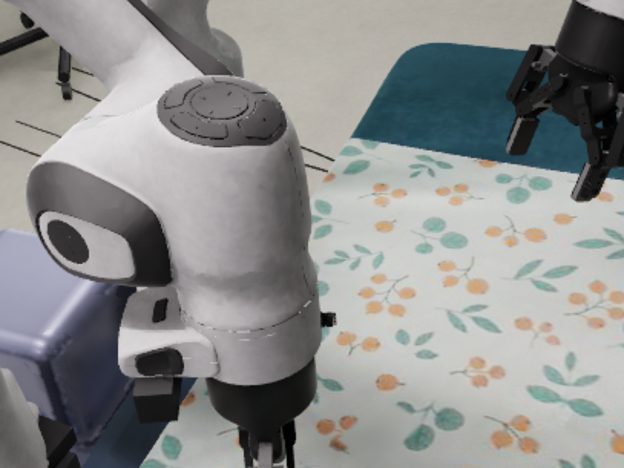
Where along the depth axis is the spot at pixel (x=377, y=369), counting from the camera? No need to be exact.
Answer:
Roughly 42 inches.
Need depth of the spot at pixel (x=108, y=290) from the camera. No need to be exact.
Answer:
About 47 inches.
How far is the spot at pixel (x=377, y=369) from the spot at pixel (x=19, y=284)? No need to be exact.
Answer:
Around 18 inches, point to point.
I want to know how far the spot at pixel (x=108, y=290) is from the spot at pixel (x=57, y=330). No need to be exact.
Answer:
They're about 4 inches apart.
